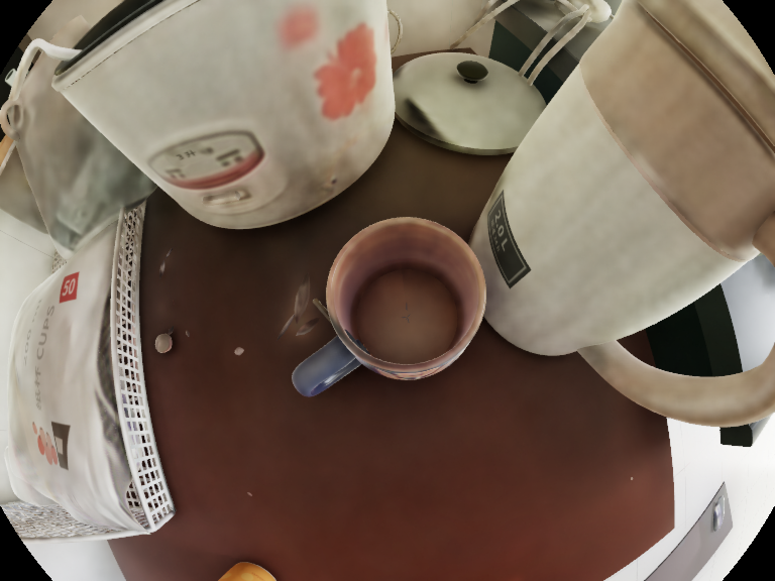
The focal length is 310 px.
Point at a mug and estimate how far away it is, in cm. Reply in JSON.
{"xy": [395, 280], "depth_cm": 24.5}
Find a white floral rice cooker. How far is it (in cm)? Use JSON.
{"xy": [229, 131], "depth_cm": 14.2}
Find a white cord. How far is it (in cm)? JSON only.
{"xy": [585, 7], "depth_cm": 20.0}
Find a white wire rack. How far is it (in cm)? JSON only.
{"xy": [165, 501], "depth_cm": 19.2}
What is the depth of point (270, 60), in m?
0.12
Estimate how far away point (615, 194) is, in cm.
8.0
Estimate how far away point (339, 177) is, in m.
0.23
